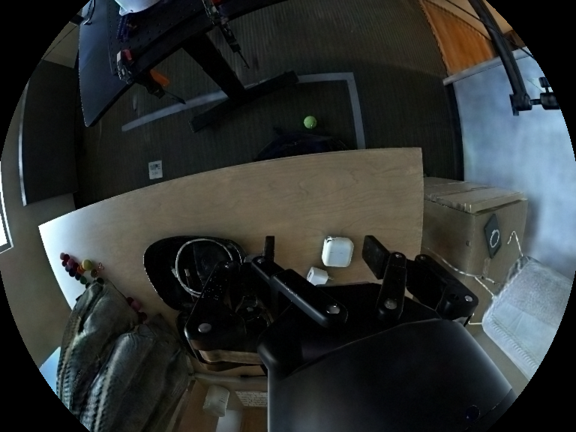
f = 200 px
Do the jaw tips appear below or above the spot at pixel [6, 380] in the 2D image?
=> above
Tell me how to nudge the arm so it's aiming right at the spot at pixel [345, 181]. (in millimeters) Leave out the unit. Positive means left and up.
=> -69, 30
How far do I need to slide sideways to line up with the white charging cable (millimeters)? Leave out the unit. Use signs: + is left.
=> 159
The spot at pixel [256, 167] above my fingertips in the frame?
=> yes
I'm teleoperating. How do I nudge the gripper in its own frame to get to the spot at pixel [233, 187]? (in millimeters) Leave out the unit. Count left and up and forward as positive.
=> 108, 22, 157
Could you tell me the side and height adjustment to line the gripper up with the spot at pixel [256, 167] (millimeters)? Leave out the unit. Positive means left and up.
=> 70, 51
